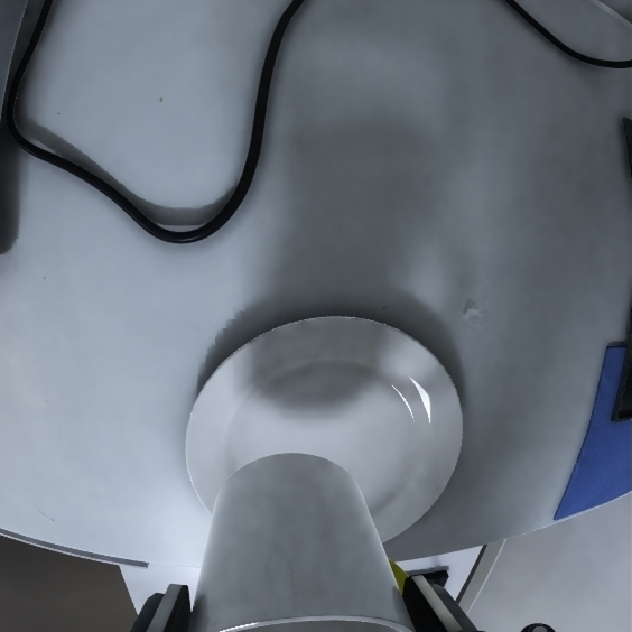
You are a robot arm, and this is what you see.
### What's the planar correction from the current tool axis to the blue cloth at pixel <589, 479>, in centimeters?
right by 32.0 cm / down by 4.1 cm

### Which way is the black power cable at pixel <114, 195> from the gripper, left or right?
left

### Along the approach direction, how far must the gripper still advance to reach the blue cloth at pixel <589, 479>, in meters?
about 0.134 m

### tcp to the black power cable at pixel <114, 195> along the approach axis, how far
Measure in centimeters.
about 7.0 cm

